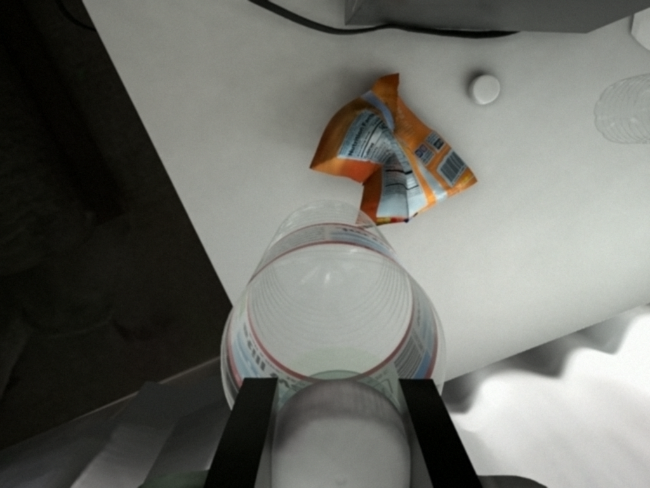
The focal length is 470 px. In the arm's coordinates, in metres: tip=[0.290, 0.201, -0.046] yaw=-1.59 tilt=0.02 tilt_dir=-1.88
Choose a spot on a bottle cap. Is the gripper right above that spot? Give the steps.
Bottle cap: at (480, 88)
Where the gripper would land: (336, 407)
Error right in the picture ≈ 0.157 m
Error up in the picture ≈ 0.110 m
Picture right, in the arm's axes = (cos(yaw), sin(yaw)) = (cos(-1.59), sin(-1.59)) = (-0.019, -1.000)
Picture up, in the arm's axes = (-sin(yaw), cos(yaw)) = (1.000, -0.019)
Move = error right * picture right + error up * picture up = 0.157 * (-0.019, -1.000) + 0.110 * (1.000, -0.019) = (0.107, -0.159) m
Goal = tip + move = (0.290, 0.201) + (0.107, -0.159) = (0.397, 0.042) m
Length of the move = sqrt(0.107^2 + (-0.159)^2) = 0.192 m
Lined up (within 0.02 m)? 0.192 >= 0.02, so no
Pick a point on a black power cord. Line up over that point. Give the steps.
Black power cord: at (292, 16)
Where the gripper would land: (336, 407)
Error right in the picture ≈ -0.023 m
Error up in the picture ≈ 0.165 m
Picture right, in the arm's axes = (cos(yaw), sin(yaw)) = (cos(-1.59), sin(-1.59)) = (-0.019, -1.000)
Picture up, in the arm's axes = (-sin(yaw), cos(yaw)) = (1.000, -0.019)
Move = error right * picture right + error up * picture up = -0.023 * (-0.019, -1.000) + 0.165 * (1.000, -0.019) = (0.165, 0.020) m
Goal = tip + move = (0.290, 0.201) + (0.165, 0.020) = (0.455, 0.221) m
Length of the move = sqrt(0.165^2 + 0.020^2) = 0.166 m
Lined up to begin with (within 0.02 m)? 0.166 >= 0.02, so no
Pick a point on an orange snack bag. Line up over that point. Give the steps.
Orange snack bag: at (391, 159)
Where the gripper would land: (336, 407)
Error right in the picture ≈ 0.066 m
Error up in the picture ≈ 0.043 m
Picture right, in the arm's axes = (cos(yaw), sin(yaw)) = (cos(-1.59), sin(-1.59)) = (-0.019, -1.000)
Picture up, in the arm's axes = (-sin(yaw), cos(yaw)) = (1.000, -0.019)
Move = error right * picture right + error up * picture up = 0.066 * (-0.019, -1.000) + 0.043 * (1.000, -0.019) = (0.042, -0.067) m
Goal = tip + move = (0.290, 0.201) + (0.042, -0.067) = (0.332, 0.134) m
Length of the move = sqrt(0.042^2 + (-0.067)^2) = 0.079 m
Lined up to begin with (within 0.02 m)? 0.079 >= 0.02, so no
